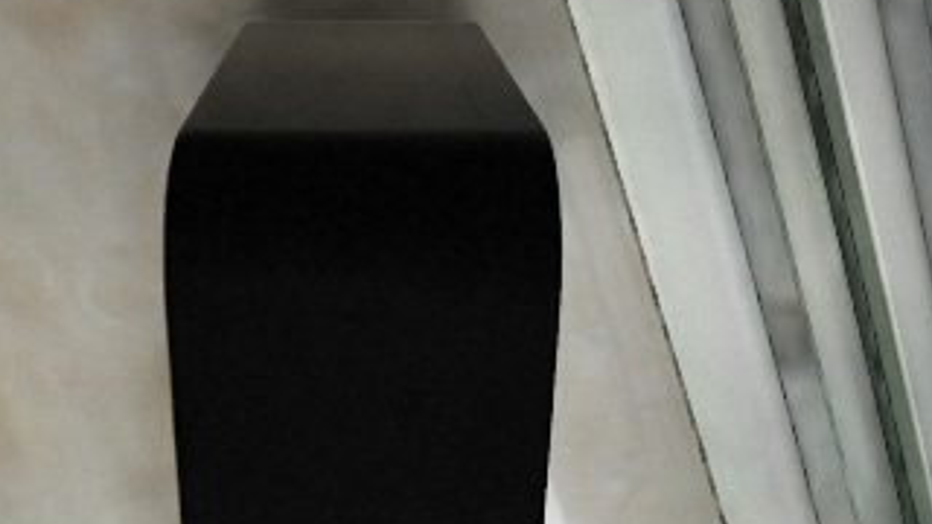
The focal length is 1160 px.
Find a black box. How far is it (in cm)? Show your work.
Location: (295, 199)
Edge pixels: (172, 407), (553, 407)
Size in pixels = 553 - 172 = 381 px
Real size ≈ 4.0 cm
Depth = focal length * real size / size in pixels = 1160 * 4.0 / 381 = 12.2 cm
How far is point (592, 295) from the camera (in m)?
0.235
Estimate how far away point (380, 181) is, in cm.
11.9
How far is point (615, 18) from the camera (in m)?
0.230
